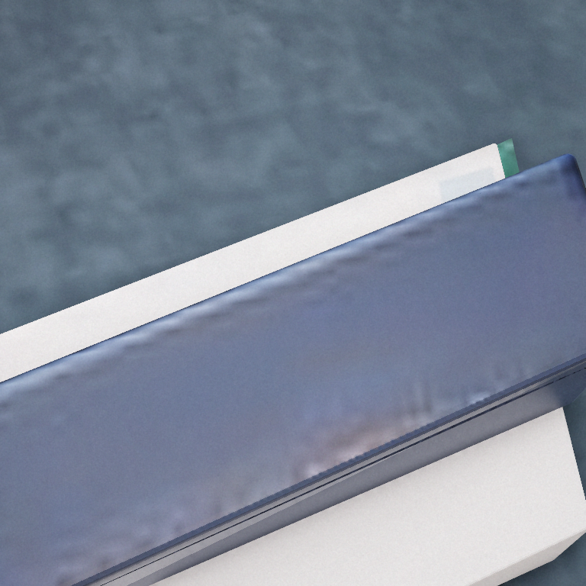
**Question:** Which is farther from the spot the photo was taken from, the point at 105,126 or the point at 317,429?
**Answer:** point at 105,126

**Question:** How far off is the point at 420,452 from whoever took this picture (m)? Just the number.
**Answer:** 0.322

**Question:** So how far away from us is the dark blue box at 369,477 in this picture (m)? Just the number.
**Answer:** 0.322

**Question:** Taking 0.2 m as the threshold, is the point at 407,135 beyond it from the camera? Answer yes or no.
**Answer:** Yes

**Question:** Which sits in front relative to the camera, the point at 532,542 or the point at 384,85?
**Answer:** point at 532,542

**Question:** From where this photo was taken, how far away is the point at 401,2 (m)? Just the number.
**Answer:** 0.443

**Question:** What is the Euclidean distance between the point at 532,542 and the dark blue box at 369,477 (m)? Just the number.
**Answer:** 0.047

